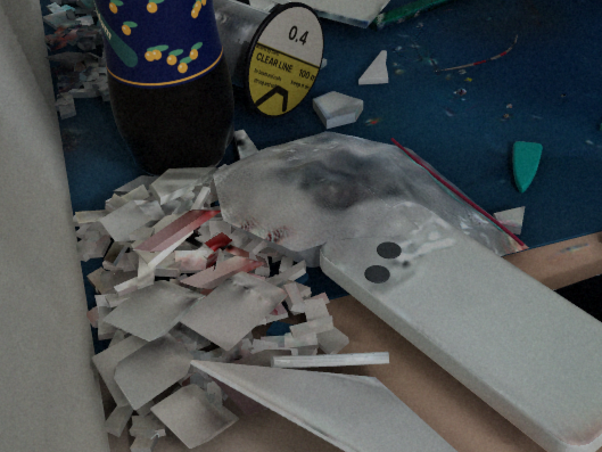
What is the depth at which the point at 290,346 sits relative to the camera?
0.361 meters

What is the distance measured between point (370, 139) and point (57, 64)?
0.766ft

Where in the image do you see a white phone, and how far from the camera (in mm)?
(452,322), 346 mm

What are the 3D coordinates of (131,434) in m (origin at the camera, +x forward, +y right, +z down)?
(0.336, -0.068, 0.083)

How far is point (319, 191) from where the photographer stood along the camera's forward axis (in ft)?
1.367

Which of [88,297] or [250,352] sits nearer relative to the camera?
[250,352]

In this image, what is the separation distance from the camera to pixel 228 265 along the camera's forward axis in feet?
1.276

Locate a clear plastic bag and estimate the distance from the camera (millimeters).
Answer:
(336, 194), 416 millimeters

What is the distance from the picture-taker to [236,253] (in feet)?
1.305

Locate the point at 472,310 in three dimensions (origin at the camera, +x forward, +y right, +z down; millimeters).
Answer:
(352, 72, 35)

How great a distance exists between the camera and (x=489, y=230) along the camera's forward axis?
1.320ft

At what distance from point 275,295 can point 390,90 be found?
0.662ft

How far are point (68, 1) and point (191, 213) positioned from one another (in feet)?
1.068

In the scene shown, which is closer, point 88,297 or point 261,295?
point 261,295

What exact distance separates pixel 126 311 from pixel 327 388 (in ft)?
0.337

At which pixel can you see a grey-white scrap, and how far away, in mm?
(166, 362), 346 mm

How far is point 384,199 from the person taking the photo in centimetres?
41.3

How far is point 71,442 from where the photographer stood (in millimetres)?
285

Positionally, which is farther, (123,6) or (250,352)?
(123,6)

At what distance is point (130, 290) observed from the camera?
1.253 ft
